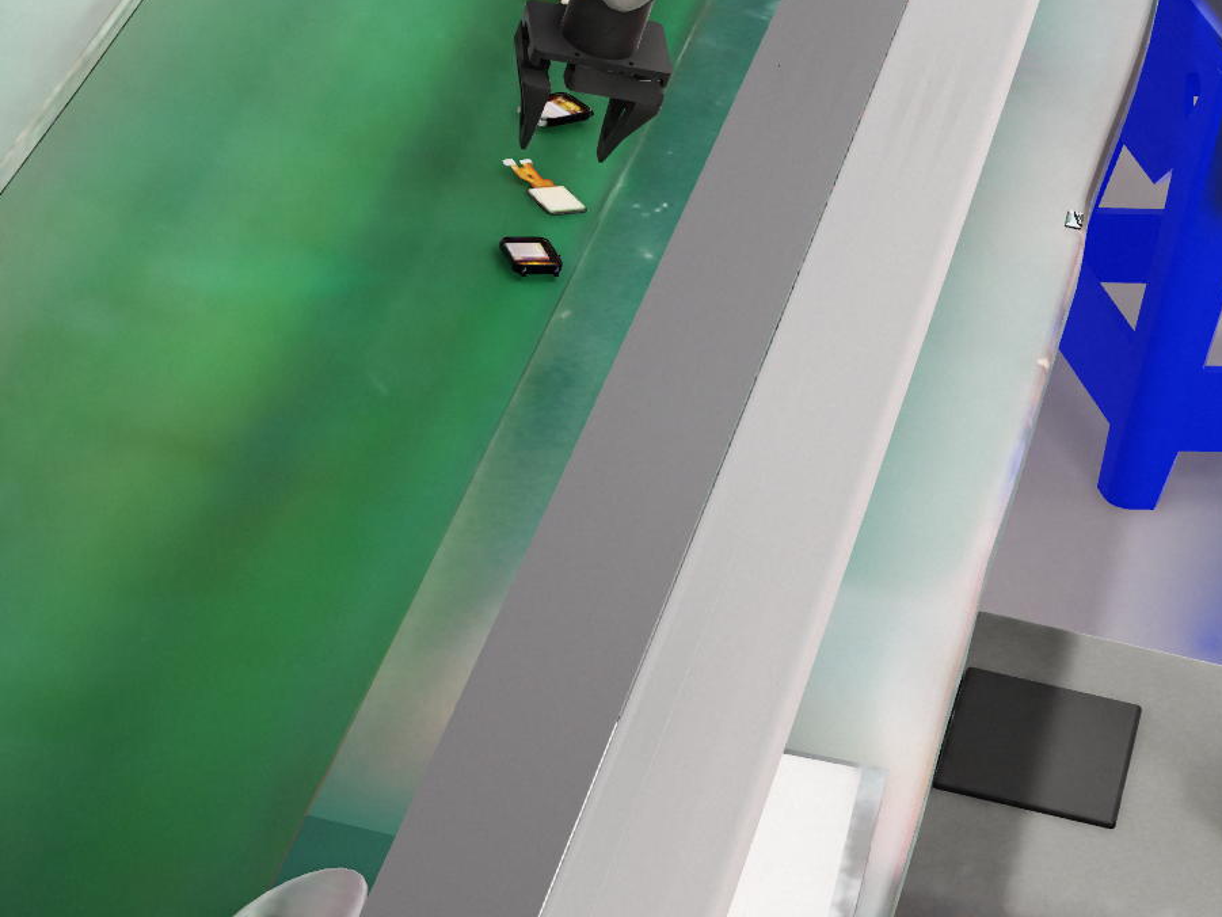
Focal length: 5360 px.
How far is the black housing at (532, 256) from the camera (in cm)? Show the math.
True size ≈ 4.1 cm
Edge pixels: (503, 256), (560, 256)
Size in the image = 560 − 503 = 57 px
Depth = focal length × true size / size in the image = 5360 × 4.1 / 57 = 385.5 cm
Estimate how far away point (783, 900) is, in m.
3.095
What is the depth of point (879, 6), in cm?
272.6
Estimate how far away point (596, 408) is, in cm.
228.5
